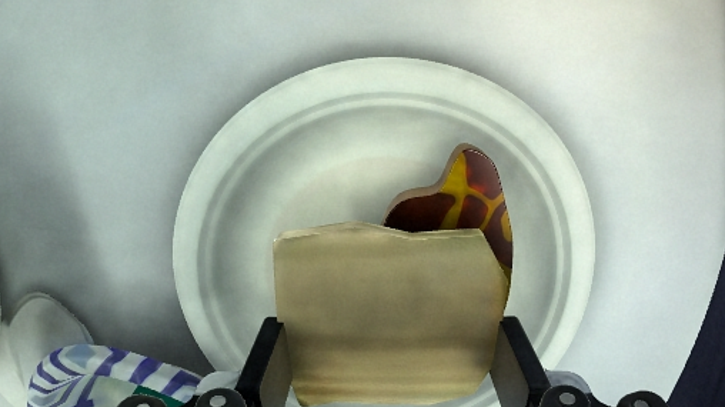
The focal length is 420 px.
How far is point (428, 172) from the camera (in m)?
0.138
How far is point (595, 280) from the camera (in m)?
0.157
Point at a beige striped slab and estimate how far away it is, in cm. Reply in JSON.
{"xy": [377, 319], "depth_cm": 12.4}
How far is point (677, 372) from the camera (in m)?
0.178
